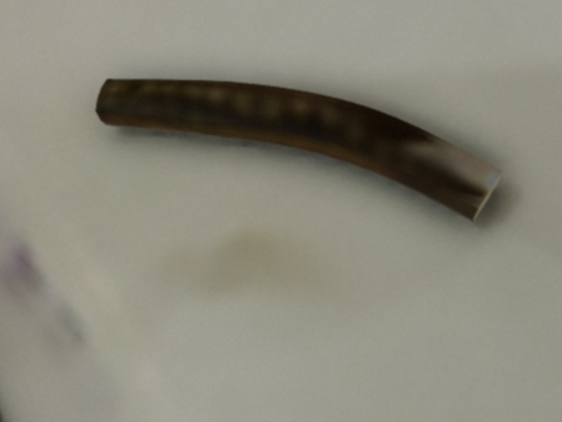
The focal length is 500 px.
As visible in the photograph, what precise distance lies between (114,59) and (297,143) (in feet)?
0.189

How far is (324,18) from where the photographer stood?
11.5 centimetres

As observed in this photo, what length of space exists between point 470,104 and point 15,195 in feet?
0.336

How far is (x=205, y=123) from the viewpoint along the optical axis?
0.337ft

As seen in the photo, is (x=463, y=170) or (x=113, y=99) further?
(x=113, y=99)

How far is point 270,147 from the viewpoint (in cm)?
10.6

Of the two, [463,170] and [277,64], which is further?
[277,64]

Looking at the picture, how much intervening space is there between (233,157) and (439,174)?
0.044m

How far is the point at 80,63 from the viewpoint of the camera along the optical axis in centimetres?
12.7

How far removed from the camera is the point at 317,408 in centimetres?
8.7

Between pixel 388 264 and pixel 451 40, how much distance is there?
5.1 centimetres

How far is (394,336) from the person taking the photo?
0.088 metres

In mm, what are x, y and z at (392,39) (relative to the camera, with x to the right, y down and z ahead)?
(25, -38, 109)

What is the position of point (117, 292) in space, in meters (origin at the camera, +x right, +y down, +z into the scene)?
(-0.033, 0.016, 0.103)

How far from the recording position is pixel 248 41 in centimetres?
11.7

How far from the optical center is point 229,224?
4.03 inches

